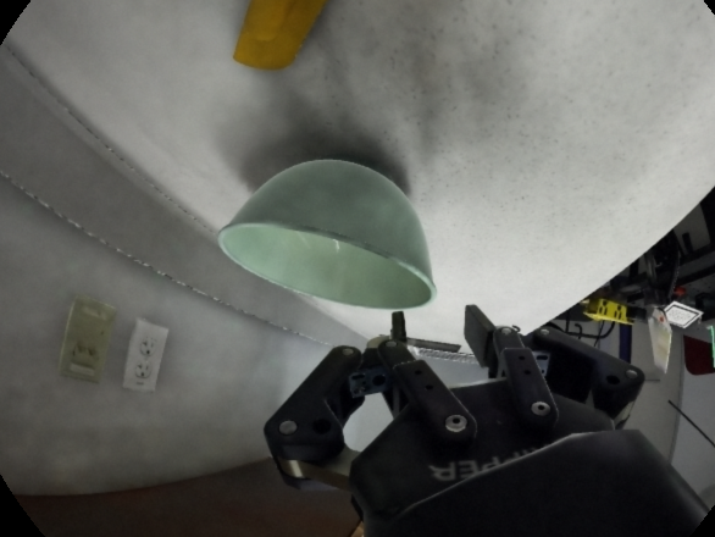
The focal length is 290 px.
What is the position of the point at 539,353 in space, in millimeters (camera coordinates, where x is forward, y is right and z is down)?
(109, 81, 38)

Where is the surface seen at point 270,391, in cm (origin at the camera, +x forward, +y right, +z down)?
(72.2, -23.7, 33.2)

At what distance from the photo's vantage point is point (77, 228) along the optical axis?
0.816 feet

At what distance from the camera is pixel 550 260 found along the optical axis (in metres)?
0.280

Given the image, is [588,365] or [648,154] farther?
[648,154]

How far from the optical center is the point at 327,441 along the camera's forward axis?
7.2cm

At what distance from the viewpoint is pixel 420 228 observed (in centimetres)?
18.6

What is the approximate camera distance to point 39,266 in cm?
20.0

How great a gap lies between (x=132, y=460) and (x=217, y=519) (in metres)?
0.175

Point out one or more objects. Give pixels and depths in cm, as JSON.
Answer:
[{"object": "spatula", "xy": [278, 6], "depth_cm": 9.5}, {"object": "green bowl", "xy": [342, 243], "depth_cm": 29.2}]

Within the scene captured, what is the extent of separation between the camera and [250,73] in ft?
0.483

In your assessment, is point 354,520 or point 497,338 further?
point 354,520

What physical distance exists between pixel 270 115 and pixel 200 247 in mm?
343

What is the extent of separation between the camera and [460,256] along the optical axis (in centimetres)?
33.2

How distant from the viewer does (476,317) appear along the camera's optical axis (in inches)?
5.61

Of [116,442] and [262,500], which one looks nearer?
[116,442]

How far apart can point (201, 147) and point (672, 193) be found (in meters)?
0.405

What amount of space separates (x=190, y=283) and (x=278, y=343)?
0.364m
